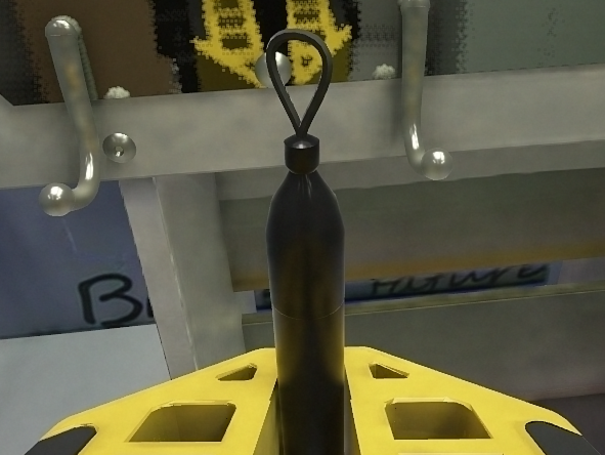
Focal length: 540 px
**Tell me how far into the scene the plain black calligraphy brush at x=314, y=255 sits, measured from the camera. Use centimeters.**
6.2cm

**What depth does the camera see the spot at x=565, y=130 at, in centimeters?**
14.5cm

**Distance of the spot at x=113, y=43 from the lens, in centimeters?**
12.3cm

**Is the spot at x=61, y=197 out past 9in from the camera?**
No

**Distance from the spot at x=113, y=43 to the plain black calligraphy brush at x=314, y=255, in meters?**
0.089m

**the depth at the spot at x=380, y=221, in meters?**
0.322m

